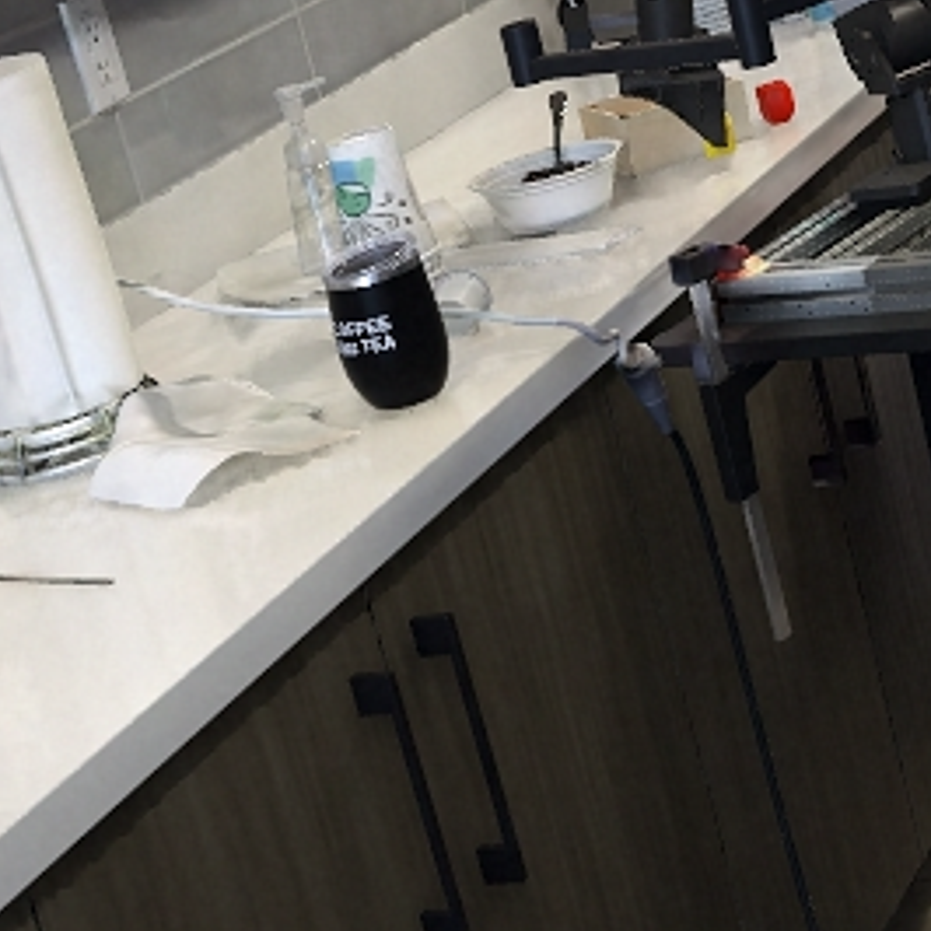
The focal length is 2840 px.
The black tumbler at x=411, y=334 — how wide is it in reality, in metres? 0.09
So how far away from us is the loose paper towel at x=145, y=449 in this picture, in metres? 2.24
